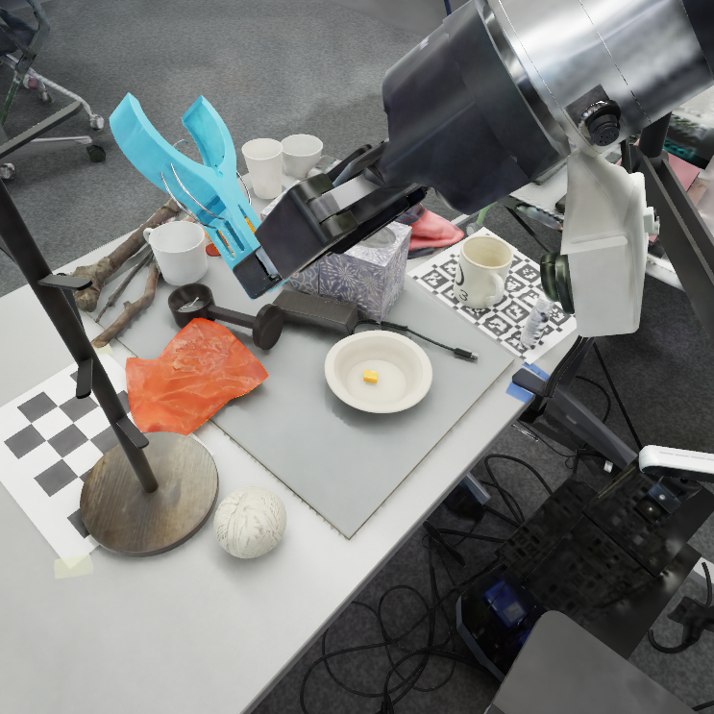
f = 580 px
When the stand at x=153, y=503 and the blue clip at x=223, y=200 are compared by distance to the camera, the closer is the blue clip.
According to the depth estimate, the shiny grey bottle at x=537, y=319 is 88.6 cm from the camera.
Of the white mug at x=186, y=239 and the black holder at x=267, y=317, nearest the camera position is the black holder.
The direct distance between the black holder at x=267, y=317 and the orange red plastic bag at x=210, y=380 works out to 12.7 cm.
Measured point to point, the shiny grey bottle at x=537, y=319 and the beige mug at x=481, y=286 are 11.3 cm apart.
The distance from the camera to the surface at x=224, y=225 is 32.4 cm.
